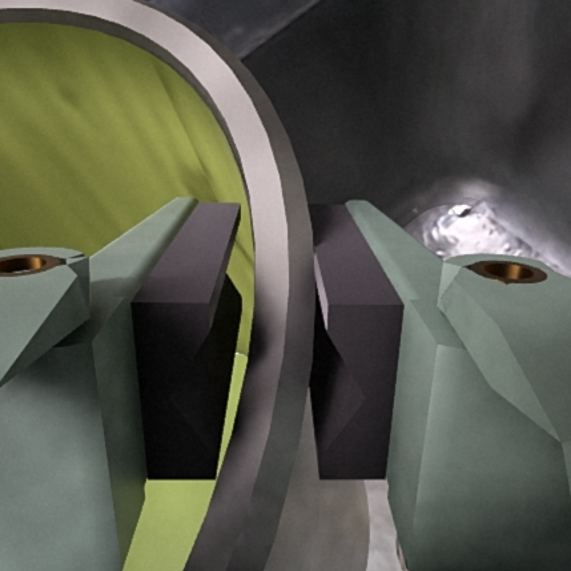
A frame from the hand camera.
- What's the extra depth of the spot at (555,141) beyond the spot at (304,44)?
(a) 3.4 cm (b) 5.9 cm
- (b) 5.9 cm
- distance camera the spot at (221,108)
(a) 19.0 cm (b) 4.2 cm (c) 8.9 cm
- (c) 8.9 cm
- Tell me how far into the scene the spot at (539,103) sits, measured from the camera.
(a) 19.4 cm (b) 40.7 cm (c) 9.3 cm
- (b) 40.7 cm
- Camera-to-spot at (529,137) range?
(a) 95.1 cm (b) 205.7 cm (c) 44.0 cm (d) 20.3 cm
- (c) 44.0 cm
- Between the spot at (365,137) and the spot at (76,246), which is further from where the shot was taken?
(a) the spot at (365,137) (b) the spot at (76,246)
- (a) the spot at (365,137)
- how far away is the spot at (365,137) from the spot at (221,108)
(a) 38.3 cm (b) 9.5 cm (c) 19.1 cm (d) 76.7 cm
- (a) 38.3 cm
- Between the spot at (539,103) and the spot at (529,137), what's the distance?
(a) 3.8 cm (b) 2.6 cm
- (a) 3.8 cm
